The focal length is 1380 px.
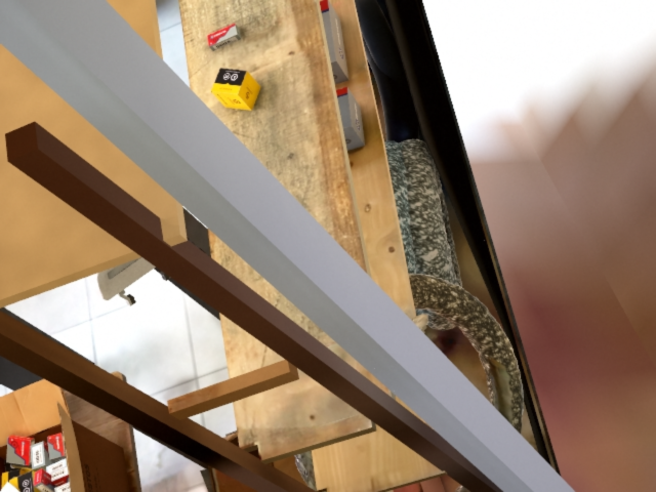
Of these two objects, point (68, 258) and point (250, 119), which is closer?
point (68, 258)

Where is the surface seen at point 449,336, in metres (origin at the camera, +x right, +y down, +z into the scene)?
(0.350, 0.262, 3.987)

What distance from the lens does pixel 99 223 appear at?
1823 mm

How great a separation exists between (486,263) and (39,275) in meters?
2.098

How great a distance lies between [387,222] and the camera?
3313 mm

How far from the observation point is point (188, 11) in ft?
10.726

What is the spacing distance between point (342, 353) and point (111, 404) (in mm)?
595

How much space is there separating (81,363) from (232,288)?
0.296 metres

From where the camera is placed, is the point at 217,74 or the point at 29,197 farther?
the point at 217,74

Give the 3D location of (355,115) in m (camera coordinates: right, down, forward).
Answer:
(0.068, -0.325, 3.439)

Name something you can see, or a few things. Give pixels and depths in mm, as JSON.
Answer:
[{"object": "small red grey box", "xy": [214, 40], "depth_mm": 3171}, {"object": "silver wrapped tyre", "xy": [459, 300], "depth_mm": 3525}]

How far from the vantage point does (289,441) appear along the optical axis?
268.8 centimetres

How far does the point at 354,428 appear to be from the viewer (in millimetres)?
2644

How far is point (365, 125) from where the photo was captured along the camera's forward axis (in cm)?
348.4

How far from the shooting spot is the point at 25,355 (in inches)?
81.11

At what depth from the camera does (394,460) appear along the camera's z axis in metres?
2.984

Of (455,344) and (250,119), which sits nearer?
(250,119)

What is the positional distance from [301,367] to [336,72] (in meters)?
1.363
